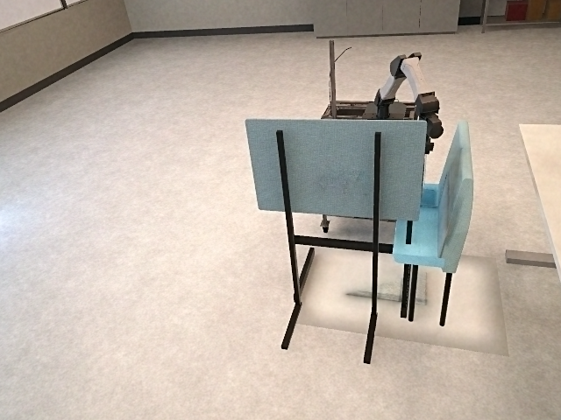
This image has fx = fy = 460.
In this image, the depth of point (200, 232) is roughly two hundred ninety-two centimetres.
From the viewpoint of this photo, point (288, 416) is one hundred eighty-four centimetres away.
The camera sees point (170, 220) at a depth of three hundred six centimetres.
